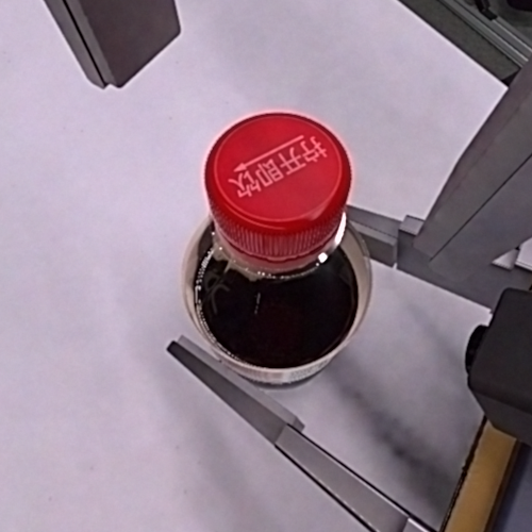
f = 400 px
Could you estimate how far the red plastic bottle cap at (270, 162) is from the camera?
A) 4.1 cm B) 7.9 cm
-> B
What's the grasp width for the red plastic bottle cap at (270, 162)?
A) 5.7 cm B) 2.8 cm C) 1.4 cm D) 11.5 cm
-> B
